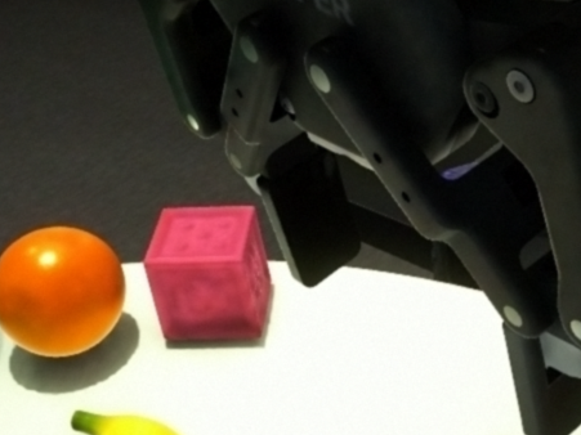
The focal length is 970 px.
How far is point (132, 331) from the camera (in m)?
0.563
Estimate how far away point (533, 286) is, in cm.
17.9
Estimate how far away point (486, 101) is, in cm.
14.9
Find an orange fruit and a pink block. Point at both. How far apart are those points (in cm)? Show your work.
Orange fruit: pixel (30, 299), depth ≈ 50.2 cm
Pink block: pixel (222, 258), depth ≈ 52.2 cm
Offset across the image ≈ 9.9 cm
Depth offset = 52.2 - 50.2 = 2.0 cm
Total distance = sqrt(offset across the image^2 + depth offset^2) = sqrt(9.9^2 + 2.0^2) = 10.1 cm
